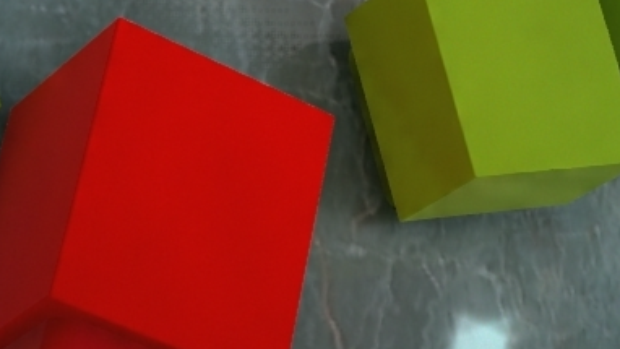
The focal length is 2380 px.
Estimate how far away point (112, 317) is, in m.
0.274
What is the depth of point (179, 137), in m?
0.288
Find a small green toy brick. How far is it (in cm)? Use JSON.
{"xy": [502, 130], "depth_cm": 32.6}
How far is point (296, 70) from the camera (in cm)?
34.1
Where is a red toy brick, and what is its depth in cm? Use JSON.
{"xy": [138, 335], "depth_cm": 27.6}
